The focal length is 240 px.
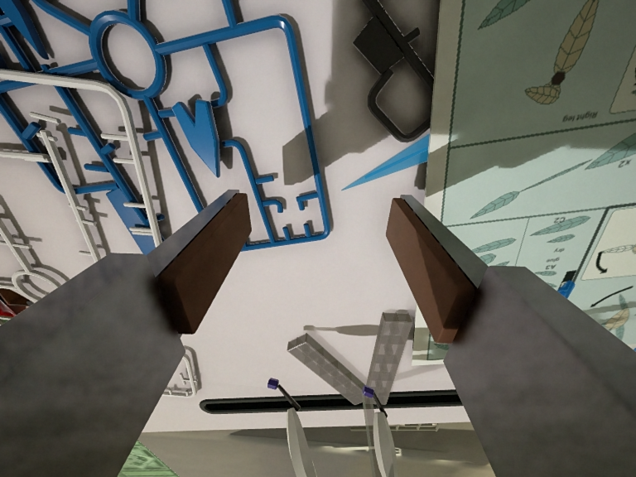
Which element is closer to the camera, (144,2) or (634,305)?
(144,2)

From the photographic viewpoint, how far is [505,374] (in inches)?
1.35

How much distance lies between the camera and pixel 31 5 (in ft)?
0.259

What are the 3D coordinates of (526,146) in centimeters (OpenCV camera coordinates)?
(7.9, -3.5, 9.0)

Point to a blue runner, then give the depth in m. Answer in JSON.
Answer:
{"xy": [242, 29], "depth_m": 0.078}

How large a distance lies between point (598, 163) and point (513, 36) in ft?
0.202

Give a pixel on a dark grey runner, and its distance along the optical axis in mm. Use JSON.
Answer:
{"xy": [373, 40], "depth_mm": 79}

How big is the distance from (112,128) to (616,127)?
19.3 cm

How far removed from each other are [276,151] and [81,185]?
0.093 m

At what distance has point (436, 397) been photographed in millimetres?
197

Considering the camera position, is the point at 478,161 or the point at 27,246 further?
the point at 27,246

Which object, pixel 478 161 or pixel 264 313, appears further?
pixel 264 313

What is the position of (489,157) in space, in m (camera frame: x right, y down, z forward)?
(0.067, -0.032, 0.093)

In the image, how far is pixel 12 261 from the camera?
5.22 inches

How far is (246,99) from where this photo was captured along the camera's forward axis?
0.091m

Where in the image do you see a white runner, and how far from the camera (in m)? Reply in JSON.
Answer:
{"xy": [27, 75], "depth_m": 0.083}

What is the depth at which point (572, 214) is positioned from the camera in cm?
10.3

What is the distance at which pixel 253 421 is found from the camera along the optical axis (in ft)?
0.716

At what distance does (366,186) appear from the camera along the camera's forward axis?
106 millimetres
